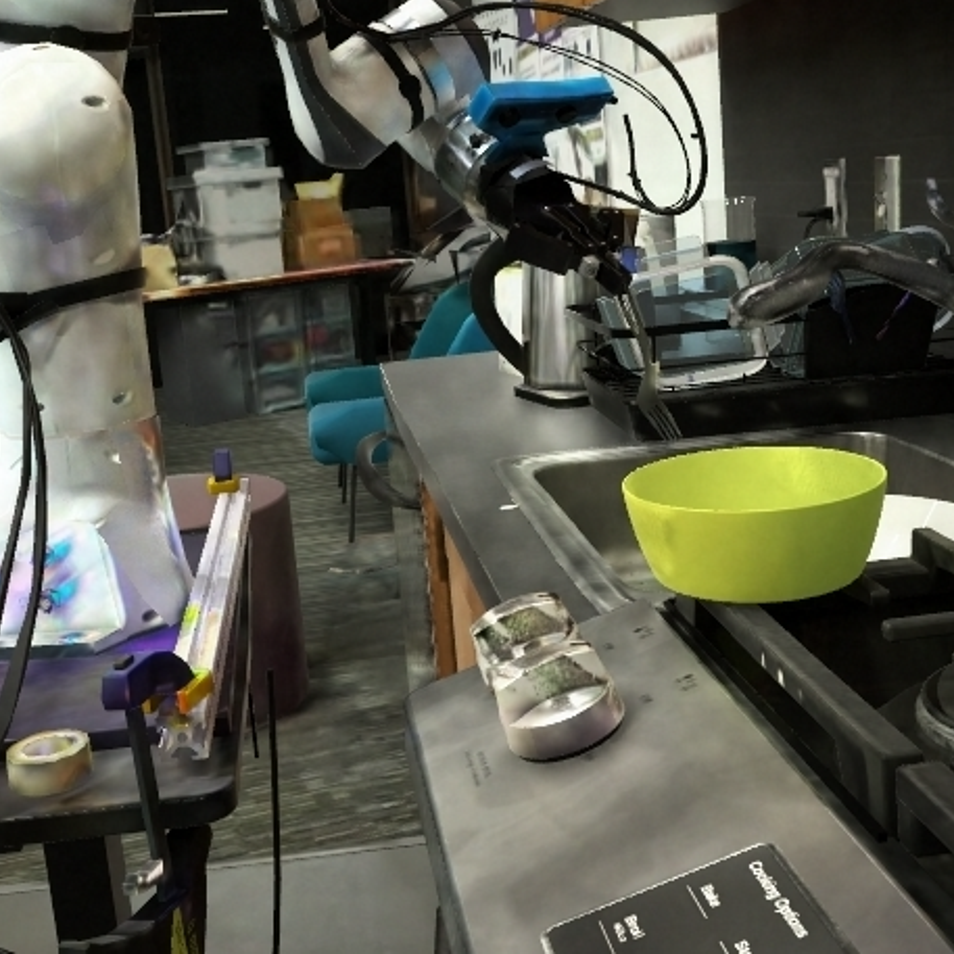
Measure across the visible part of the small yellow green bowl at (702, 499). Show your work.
True size: about 10.6 cm
Opposite edges: (633, 525), (878, 525)
Apparent size = 878 - 633 = 245 px
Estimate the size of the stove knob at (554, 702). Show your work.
True size: about 5.0 cm
Opposite edges: (502, 724), (613, 679)
Apparent size = sqrt((613 - 502)^2 + (724 - 679)^2) = 120 px
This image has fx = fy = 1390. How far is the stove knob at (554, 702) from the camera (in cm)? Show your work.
Depth = focal length * true size / apparent size = 1390 * 5.0 / 120 = 57.9 cm
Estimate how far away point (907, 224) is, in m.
1.655
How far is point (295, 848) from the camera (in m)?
2.473
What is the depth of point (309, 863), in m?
2.414
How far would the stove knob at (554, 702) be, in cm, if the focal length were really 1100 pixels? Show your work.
Depth = focal length * true size / apparent size = 1100 * 5.0 / 120 = 45.8 cm
